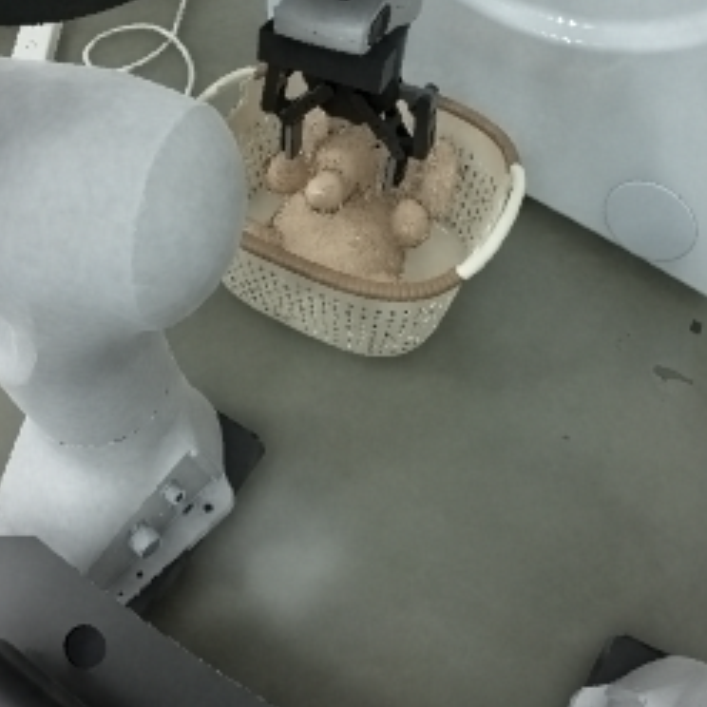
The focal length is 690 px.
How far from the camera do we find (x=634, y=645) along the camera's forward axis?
49.1cm

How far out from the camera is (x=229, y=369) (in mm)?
644

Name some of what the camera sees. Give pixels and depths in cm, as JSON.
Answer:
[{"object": "laundry basket", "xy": [434, 289], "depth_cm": 50.8}]

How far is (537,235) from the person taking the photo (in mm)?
735

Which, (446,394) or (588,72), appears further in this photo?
(446,394)

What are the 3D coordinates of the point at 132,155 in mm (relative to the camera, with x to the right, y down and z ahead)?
(-77, -68, 225)

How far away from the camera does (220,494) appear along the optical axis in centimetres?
54.6

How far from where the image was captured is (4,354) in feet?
1.13

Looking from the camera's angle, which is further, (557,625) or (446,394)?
(446,394)

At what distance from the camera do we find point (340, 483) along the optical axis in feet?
1.94

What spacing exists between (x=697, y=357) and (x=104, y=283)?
0.62 metres

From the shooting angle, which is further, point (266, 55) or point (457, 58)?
point (457, 58)

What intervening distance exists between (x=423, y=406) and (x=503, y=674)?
24.9 centimetres

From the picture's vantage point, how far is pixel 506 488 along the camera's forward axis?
0.59 m

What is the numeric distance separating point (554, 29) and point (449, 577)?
483 millimetres

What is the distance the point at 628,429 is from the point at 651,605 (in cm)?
17.0

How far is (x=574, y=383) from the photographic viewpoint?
0.65m

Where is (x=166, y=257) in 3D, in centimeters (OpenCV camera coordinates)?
(-6.7, -3.3, 23.9)
